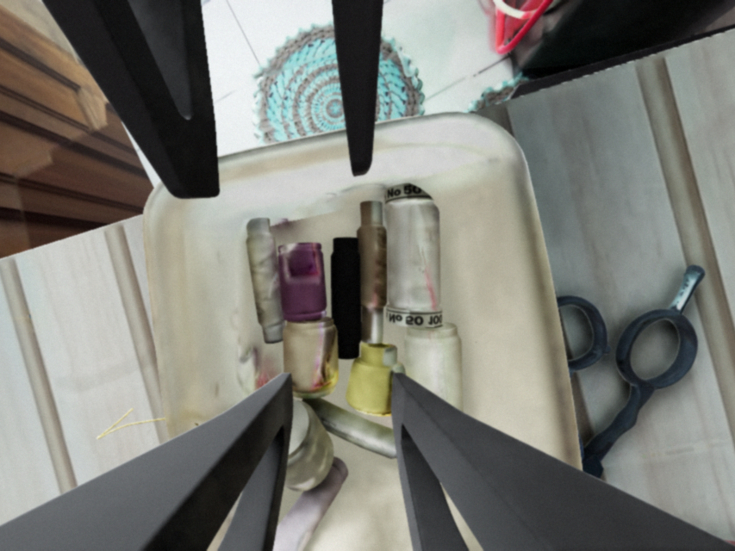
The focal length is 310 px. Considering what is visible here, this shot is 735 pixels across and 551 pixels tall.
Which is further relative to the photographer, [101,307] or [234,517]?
[101,307]

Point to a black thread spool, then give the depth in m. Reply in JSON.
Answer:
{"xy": [344, 251], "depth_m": 0.117}

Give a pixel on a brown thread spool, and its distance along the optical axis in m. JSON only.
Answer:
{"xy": [375, 232], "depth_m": 0.118}

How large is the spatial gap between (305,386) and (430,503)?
54 mm

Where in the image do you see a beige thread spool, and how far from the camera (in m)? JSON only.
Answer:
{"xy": [304, 358], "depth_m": 0.109}

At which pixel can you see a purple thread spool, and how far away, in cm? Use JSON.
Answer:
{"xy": [308, 290], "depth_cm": 11.3}

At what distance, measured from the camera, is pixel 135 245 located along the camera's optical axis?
0.13m

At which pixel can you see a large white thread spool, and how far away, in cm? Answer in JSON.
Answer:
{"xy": [423, 288], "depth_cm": 10.8}

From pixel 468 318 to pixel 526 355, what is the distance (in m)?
0.04

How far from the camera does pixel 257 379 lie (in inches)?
4.57

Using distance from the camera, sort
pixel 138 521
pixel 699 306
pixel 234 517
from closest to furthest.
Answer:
pixel 138 521 < pixel 234 517 < pixel 699 306

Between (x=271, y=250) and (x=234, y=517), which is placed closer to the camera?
(x=234, y=517)

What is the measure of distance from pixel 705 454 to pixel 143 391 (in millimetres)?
230

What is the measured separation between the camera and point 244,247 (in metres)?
0.12

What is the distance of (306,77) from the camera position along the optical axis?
0.86 metres

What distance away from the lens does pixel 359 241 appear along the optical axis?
121 millimetres

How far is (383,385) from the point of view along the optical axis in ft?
0.36

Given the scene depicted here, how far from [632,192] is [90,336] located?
0.24 meters

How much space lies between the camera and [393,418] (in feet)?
0.30

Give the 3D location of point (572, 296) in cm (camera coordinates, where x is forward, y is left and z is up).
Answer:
(12.4, -7.5, -0.8)

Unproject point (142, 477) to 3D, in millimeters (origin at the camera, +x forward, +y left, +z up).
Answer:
(35, 27, -24)

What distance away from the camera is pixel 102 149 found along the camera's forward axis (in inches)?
28.94
